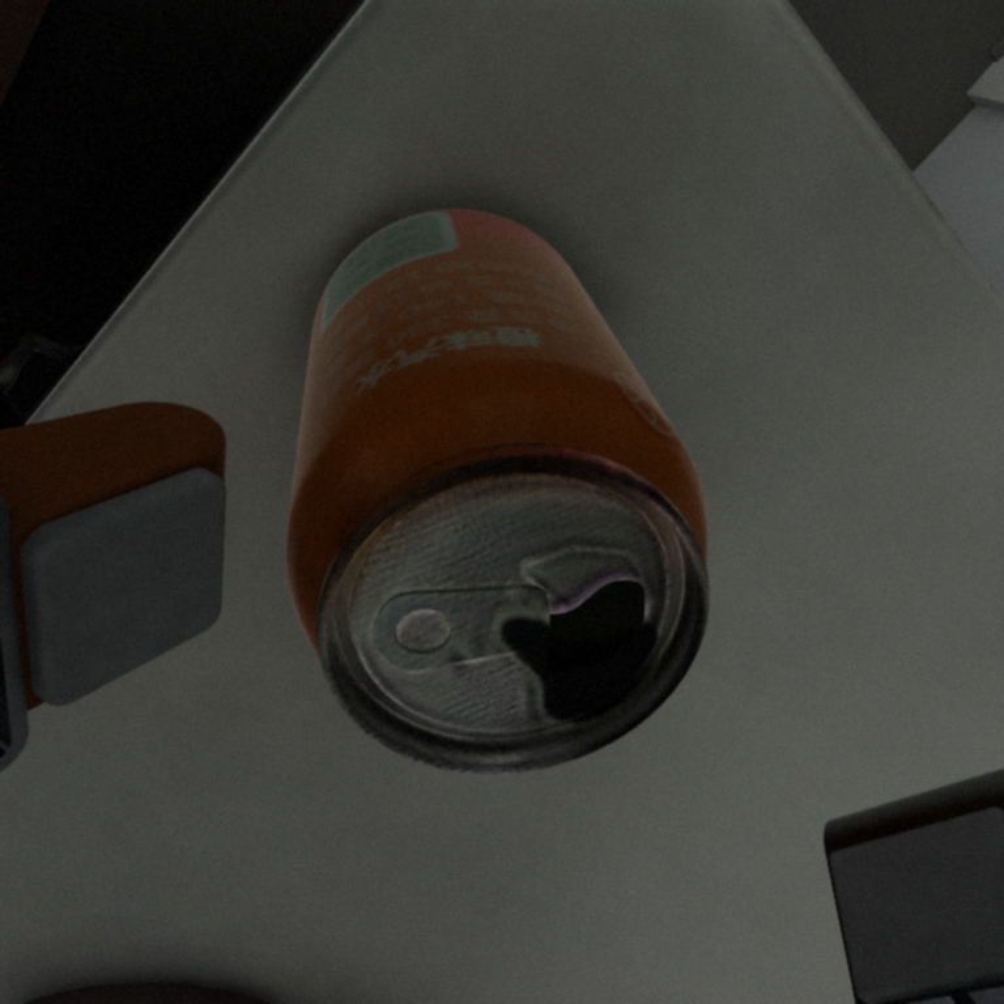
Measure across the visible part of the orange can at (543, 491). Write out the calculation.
Real span ~ 5.9 cm
Edge pixels: (291, 491), (702, 491)
Span in the image = 702 - 291 = 411 px
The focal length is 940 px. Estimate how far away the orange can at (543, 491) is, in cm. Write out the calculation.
Distance from the camera = focal length * real span / span in the image = 940 * 5.9 / 411 = 13.5 cm
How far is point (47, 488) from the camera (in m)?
0.097
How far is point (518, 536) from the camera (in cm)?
12.9
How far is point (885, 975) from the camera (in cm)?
12.7
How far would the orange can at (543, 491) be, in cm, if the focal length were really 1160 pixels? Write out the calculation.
Distance from the camera = focal length * real span / span in the image = 1160 * 5.9 / 411 = 16.7 cm
